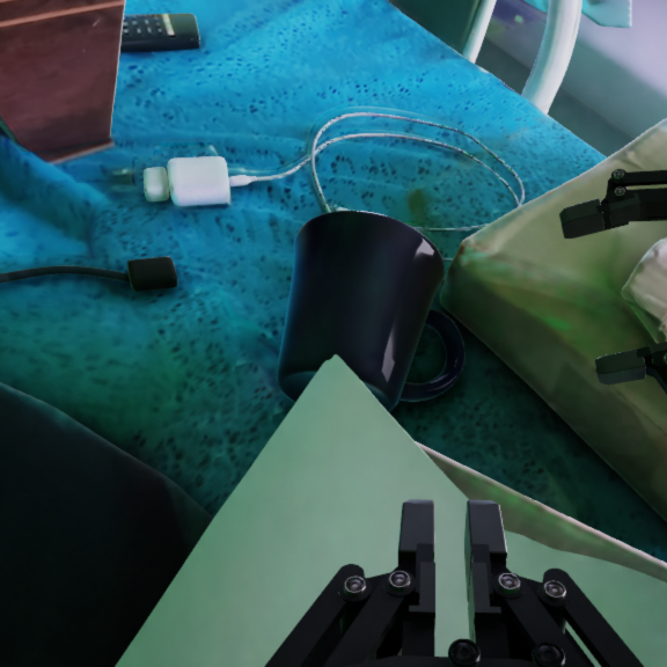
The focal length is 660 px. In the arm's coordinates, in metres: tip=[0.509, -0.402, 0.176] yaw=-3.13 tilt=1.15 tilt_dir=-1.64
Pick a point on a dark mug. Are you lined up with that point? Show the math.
Dark mug: at (352, 310)
Going straight down, the gripper lands at: (389, 621)
Gap right in the image ≈ -0.027 m
Gap up in the image ≈ 0.163 m
Image right, in the arm's axes = (cos(yaw), sin(yaw)) = (cos(-3.13), sin(-3.13)) = (-1.000, -0.012)
Image up, in the arm's axes = (-sin(yaw), cos(yaw)) = (0.012, -1.000)
Move = gap right * image right + gap up * image up = -0.027 * (-1.000, -0.012) + 0.163 * (0.012, -1.000) = (0.029, -0.163) m
Target = tip + move = (0.509, -0.402) + (0.029, -0.163) = (0.538, -0.565) m
Length of the move = sqrt(0.029^2 + (-0.163)^2) = 0.166 m
Lined up (within 0.02 m)? 0.166 >= 0.02, so no
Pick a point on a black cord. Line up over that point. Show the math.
Black cord: at (163, 266)
Going straight down, the gripper lands at: (389, 621)
Gap right in the image ≈ -0.154 m
Gap up in the image ≈ 0.234 m
Image right, in the arm's axes = (cos(yaw), sin(yaw)) = (cos(-3.13), sin(-3.13)) = (-1.000, -0.012)
Image up, in the arm's axes = (-sin(yaw), cos(yaw)) = (0.012, -1.000)
Move = gap right * image right + gap up * image up = -0.154 * (-1.000, -0.012) + 0.234 * (0.012, -1.000) = (0.157, -0.232) m
Target = tip + move = (0.509, -0.402) + (0.157, -0.232) = (0.666, -0.634) m
Length of the move = sqrt(0.157^2 + (-0.232)^2) = 0.280 m
Lined up to begin with (within 0.02 m)? 0.280 >= 0.02, so no
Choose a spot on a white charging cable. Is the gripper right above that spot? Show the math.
White charging cable: at (233, 180)
Going straight down, the gripper lands at: (389, 621)
Gap right in the image ≈ -0.125 m
Gap up in the image ≈ 0.328 m
Image right, in the arm's axes = (cos(yaw), sin(yaw)) = (cos(-3.13), sin(-3.13)) = (-1.000, -0.012)
Image up, in the arm's axes = (-sin(yaw), cos(yaw)) = (0.012, -1.000)
Move = gap right * image right + gap up * image up = -0.125 * (-1.000, -0.012) + 0.328 * (0.012, -1.000) = (0.129, -0.327) m
Target = tip + move = (0.509, -0.402) + (0.129, -0.327) = (0.638, -0.729) m
Length of the move = sqrt(0.129^2 + (-0.327)^2) = 0.352 m
Lined up (within 0.02 m)? 0.352 >= 0.02, so no
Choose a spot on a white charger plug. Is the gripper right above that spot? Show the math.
White charger plug: at (209, 174)
Going straight down, the gripper lands at: (389, 621)
Gap right in the image ≈ -0.141 m
Gap up in the image ≈ 0.321 m
Image right, in the arm's axes = (cos(yaw), sin(yaw)) = (cos(-3.13), sin(-3.13)) = (-1.000, -0.012)
Image up, in the arm's axes = (-sin(yaw), cos(yaw)) = (0.012, -1.000)
Move = gap right * image right + gap up * image up = -0.141 * (-1.000, -0.012) + 0.321 * (0.012, -1.000) = (0.145, -0.319) m
Target = tip + move = (0.509, -0.402) + (0.145, -0.319) = (0.654, -0.721) m
Length of the move = sqrt(0.145^2 + (-0.319)^2) = 0.350 m
Lined up (within 0.02 m)? 0.350 >= 0.02, so no
